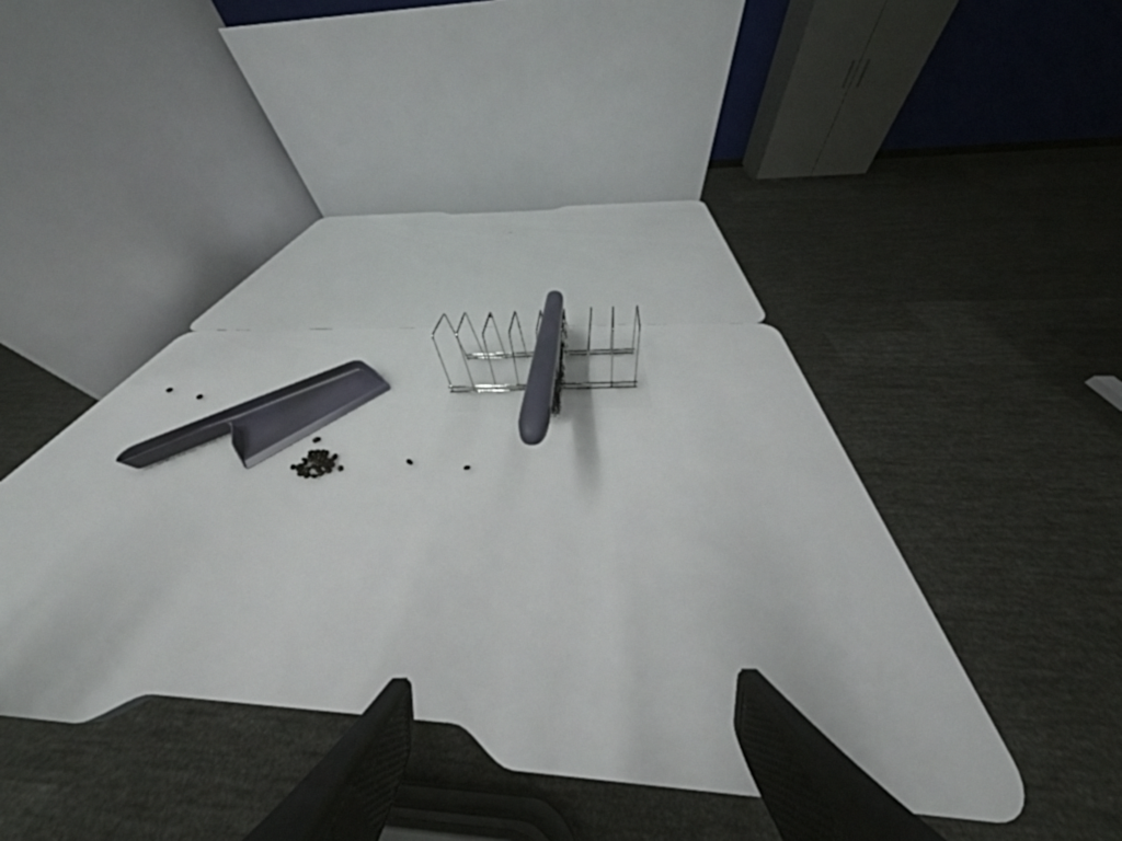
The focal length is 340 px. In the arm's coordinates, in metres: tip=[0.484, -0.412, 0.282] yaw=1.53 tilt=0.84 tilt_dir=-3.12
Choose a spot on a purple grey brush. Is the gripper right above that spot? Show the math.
Purple grey brush: pixel (541, 383)
Spot straight below the gripper: (583, 692)
Gap right in the image ≈ -0.030 m
Gap up in the image ≈ 0.243 m
Image right, in the arm's axes = (cos(yaw), sin(yaw)) = (cos(1.53), sin(1.53)) = (0.041, 0.999)
Image up, in the arm's axes = (-sin(yaw), cos(yaw)) = (-0.999, 0.041)
Move = gap right · image right + gap up · image up = -0.030 · (0.041, 0.999) + 0.243 · (-0.999, 0.041) = (-0.244, -0.020) m
Goal = tip + move = (0.484, -0.412) + (-0.244, -0.020) = (0.240, -0.432) m
Distance to move = √((-0.244)² + (-0.020)²) = 0.245 m
Lined up (within 0.02 m)? 0.245 ≥ 0.02, so no
